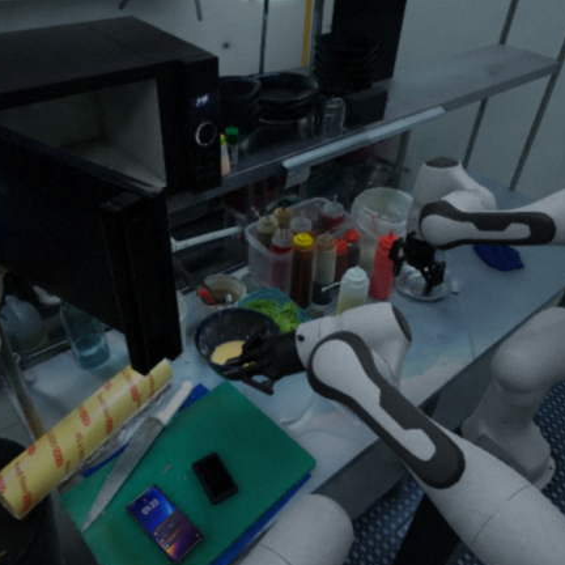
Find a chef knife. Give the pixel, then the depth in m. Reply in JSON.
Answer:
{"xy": [120, 468], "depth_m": 1.164}

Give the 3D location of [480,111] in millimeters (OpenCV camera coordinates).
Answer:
(855, -737, 2243)

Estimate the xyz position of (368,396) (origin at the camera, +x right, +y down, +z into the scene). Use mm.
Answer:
(113, 151, 684)

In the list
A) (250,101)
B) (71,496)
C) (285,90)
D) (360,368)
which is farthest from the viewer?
(285,90)

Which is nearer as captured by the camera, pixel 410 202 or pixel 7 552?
pixel 7 552

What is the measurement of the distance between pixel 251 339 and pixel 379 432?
0.357 m

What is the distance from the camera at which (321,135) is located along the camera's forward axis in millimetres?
1314

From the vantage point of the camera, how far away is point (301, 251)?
1479 mm

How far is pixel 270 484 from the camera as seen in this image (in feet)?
3.797

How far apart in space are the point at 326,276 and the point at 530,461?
71.5 centimetres

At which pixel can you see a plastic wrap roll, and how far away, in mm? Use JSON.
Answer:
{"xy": [117, 420], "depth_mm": 1213}

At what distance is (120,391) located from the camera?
123.4cm

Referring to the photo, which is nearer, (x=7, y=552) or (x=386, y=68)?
(x=7, y=552)

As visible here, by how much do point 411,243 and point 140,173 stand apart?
616 millimetres

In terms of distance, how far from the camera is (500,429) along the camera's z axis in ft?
3.894

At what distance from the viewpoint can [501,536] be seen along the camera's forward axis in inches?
23.15

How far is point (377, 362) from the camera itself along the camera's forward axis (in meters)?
0.742

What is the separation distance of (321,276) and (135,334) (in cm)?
98.5

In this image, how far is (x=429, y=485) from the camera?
630mm

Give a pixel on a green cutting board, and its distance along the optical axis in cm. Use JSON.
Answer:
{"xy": [115, 542], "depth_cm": 104.7}
